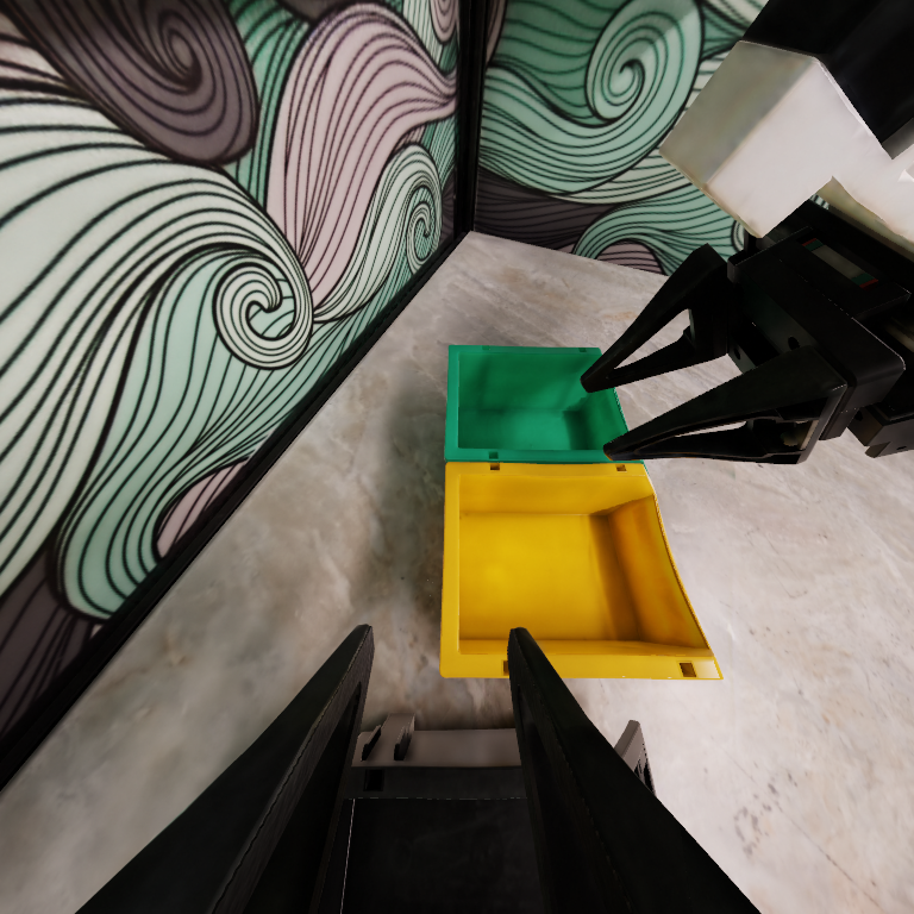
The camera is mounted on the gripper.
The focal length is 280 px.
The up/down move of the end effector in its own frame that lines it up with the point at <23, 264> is 5 inches up.
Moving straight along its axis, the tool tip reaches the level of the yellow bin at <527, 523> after 6 inches.
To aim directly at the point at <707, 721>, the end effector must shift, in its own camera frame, down.
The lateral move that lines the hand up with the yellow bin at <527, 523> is 3 inches right.
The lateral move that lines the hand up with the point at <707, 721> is 7 inches right.
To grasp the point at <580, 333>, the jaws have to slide right.
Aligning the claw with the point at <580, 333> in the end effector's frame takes 7 inches right and 4 inches up.
